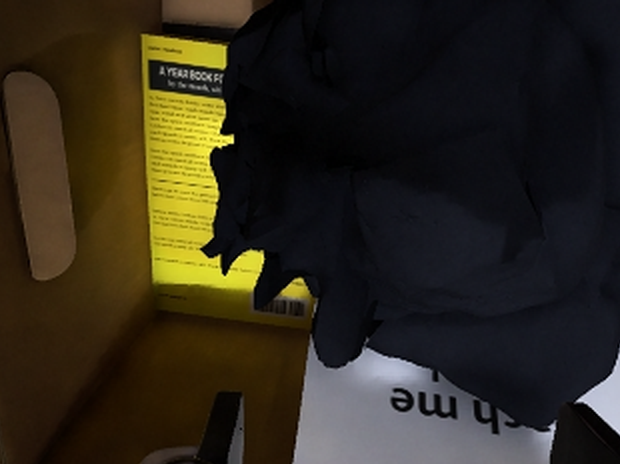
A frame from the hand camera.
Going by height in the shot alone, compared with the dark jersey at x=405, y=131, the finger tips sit lower.
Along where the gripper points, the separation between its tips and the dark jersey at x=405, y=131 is 7.9 cm.
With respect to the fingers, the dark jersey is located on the right.
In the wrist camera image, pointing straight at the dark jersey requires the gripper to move up.
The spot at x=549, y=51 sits 15.5 cm from the gripper's fingertips.
